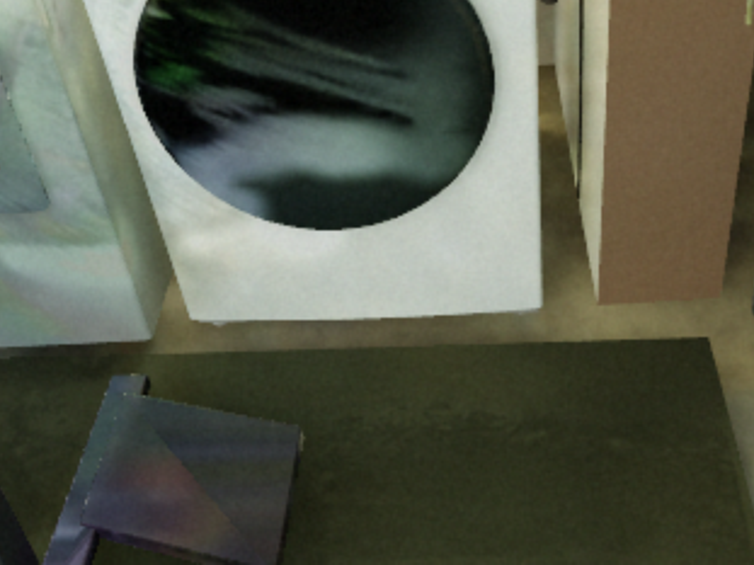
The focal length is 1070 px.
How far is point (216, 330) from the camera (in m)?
2.137
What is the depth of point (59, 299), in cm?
205.7
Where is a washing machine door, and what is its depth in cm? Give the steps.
Pixel: (277, 76)
Edge pixels: (133, 72), (493, 72)
Size in the image = 493 - 133 = 360 px
Real size: about 55.5 cm
Distance = focal length * real size / size in the image = 1070 * 55.5 / 360 = 165.0 cm
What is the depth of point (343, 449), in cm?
185.6
